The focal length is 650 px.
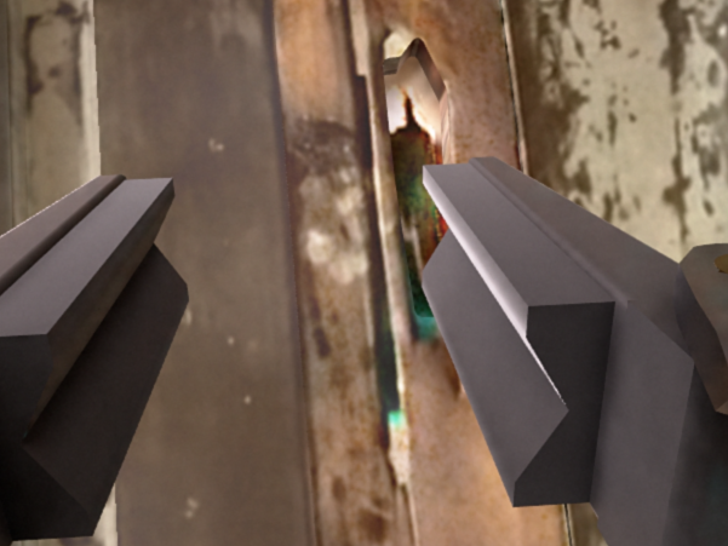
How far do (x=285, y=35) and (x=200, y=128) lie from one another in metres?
0.042

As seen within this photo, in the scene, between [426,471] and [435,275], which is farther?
[426,471]

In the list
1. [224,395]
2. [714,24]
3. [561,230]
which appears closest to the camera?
[561,230]

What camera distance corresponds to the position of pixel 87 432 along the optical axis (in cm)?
6.5

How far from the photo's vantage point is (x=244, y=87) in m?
0.207

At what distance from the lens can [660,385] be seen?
0.049 meters

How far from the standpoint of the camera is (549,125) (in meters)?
0.211

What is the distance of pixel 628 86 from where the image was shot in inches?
8.42

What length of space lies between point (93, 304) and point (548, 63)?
0.615 ft

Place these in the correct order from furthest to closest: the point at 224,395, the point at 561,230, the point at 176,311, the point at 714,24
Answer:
the point at 714,24, the point at 224,395, the point at 176,311, the point at 561,230

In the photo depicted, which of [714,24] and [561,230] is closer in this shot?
[561,230]

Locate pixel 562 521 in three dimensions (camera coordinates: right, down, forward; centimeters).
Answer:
(6.0, 7.5, 19.9)

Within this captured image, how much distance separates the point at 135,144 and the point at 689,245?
179 mm

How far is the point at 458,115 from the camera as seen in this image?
0.210 meters

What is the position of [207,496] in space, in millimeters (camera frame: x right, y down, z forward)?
(-47, 67, 193)

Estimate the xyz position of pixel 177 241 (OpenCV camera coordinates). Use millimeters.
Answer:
(-59, -10, 200)

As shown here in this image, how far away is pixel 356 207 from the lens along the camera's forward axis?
0.673 ft

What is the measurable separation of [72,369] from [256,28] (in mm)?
167

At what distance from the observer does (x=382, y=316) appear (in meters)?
0.202

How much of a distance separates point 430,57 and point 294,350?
105mm

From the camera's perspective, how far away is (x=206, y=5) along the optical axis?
20.9 cm

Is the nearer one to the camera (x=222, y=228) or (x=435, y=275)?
(x=435, y=275)
